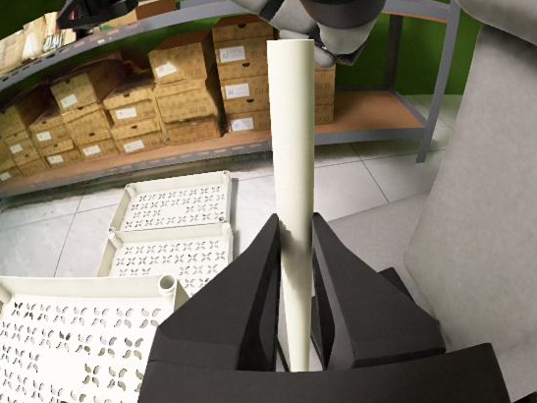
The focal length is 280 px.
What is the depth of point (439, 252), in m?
0.236
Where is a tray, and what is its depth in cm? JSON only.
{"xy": [136, 238], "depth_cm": 64.3}
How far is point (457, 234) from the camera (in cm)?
20.6
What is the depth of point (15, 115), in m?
0.574
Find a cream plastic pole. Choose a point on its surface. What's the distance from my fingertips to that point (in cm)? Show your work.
Where the fingertips would meet: at (295, 223), depth ≈ 12.0 cm
Cream plastic pole: at (297, 287), depth ≈ 12.8 cm
Forward = object depth − fingertip depth = 12.8 − 12.0 = 0.8 cm
Right of the fingertips ≈ 0.1 cm
Down from the fingertips ≈ 3.2 cm
Total distance = √(forward² + right² + down²) = √(0.8² + 0.1² + 3.2²) = 3.3 cm
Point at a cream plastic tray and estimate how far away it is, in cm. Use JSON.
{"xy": [177, 184], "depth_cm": 78.9}
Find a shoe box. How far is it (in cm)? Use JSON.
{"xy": [79, 127], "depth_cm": 67.0}
